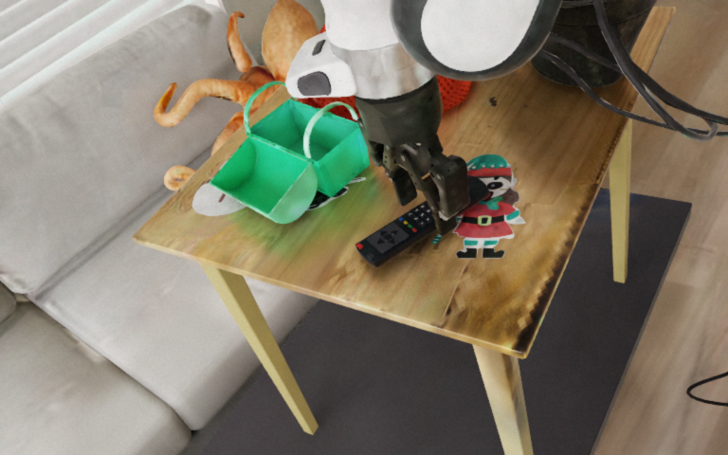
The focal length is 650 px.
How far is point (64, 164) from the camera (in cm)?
156.5
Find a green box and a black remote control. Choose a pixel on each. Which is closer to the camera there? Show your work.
Green box: pixel (273, 172), depth ≈ 80.4 cm
Black remote control: pixel (415, 222), depth ≈ 68.0 cm
Comparison: 68.0 < 80.4
Answer: black remote control
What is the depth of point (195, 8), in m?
1.815
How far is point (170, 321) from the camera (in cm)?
142.6
